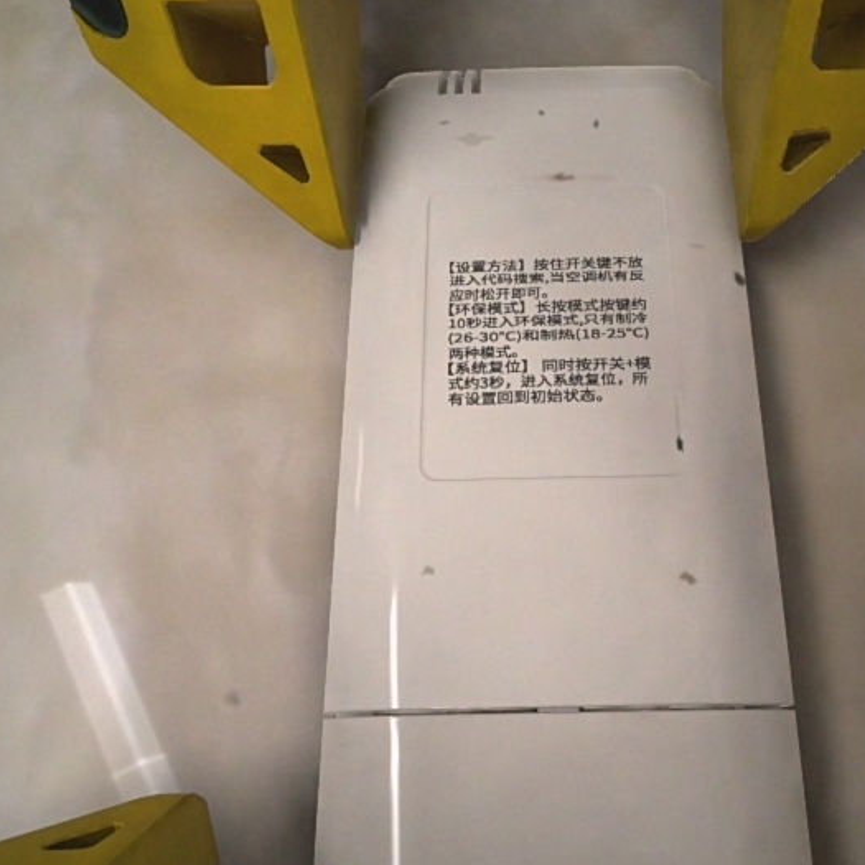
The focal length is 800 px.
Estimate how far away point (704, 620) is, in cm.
8.9
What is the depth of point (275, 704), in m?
0.106
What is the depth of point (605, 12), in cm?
14.2
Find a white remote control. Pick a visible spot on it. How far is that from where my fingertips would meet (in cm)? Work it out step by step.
Where the fingertips would meet: pixel (559, 832), depth ≈ 9.0 cm
White remote control: pixel (621, 529), depth ≈ 9.2 cm
Ahead = object depth − fingertip depth = 9.2 − 9.0 = 0.2 cm
Right of the fingertips ≈ 0.7 cm
Down from the fingertips ≈ -3.4 cm
Straight-line distance = √(ahead² + right² + down²) = √(0.2² + 0.7² + (-3.4)²) = 3.5 cm
